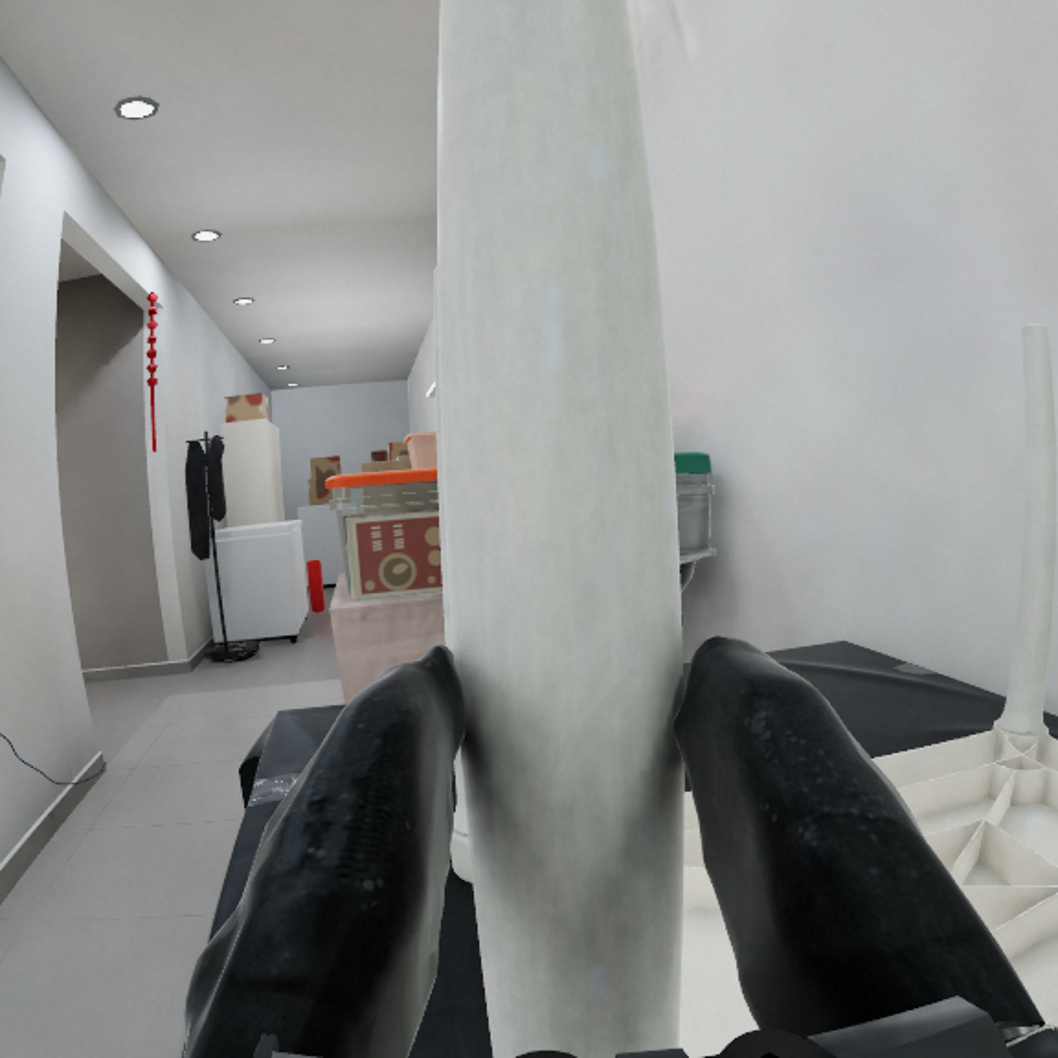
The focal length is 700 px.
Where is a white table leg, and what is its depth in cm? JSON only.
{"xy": [575, 957], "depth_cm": 9.5}
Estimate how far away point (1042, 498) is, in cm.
52.9
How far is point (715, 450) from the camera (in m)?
1.505
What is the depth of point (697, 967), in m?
0.373
